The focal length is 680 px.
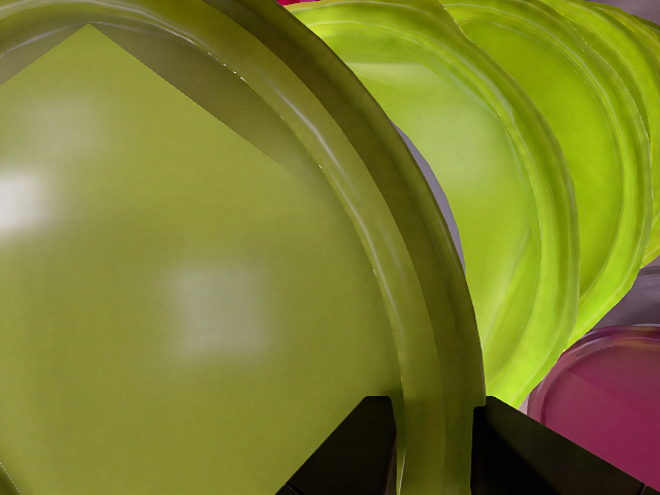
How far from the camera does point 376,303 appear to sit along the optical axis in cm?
10.2

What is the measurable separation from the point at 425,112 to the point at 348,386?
10.6cm

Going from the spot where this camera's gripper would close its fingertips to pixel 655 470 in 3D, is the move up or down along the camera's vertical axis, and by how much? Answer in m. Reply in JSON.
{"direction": "down", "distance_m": 0.105}

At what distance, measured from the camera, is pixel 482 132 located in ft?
0.605

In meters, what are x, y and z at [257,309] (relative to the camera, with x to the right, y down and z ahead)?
(-0.012, 0.010, 0.113)

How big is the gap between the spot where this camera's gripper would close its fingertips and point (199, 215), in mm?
50

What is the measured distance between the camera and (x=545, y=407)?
426mm

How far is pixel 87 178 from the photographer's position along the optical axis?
0.126m

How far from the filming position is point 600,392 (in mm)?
408

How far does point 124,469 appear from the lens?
0.463 ft

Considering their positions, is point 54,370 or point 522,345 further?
point 522,345

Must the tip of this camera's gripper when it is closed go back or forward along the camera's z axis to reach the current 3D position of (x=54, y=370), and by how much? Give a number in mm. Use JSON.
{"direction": "forward", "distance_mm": 39}

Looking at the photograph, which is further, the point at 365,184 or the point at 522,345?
the point at 522,345

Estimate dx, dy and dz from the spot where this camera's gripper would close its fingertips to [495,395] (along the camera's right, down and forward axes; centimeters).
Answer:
(3.3, 1.3, 8.6)

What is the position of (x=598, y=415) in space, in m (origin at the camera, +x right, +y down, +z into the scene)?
(0.164, 0.102, 0.412)

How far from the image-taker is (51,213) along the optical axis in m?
0.133

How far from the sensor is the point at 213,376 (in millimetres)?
122

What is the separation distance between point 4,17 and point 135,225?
4.2 cm

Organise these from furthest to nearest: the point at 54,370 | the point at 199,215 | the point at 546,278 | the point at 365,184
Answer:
the point at 546,278 > the point at 54,370 > the point at 199,215 > the point at 365,184

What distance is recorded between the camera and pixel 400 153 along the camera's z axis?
93 mm

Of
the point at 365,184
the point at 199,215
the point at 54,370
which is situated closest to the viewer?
the point at 365,184

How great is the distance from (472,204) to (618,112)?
0.209 ft

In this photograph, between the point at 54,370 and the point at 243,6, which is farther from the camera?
the point at 54,370

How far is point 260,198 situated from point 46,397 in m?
0.077

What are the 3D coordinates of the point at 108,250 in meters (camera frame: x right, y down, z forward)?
(-0.042, 0.000, 0.128)

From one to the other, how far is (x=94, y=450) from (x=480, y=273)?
0.365ft

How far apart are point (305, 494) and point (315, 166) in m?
0.050
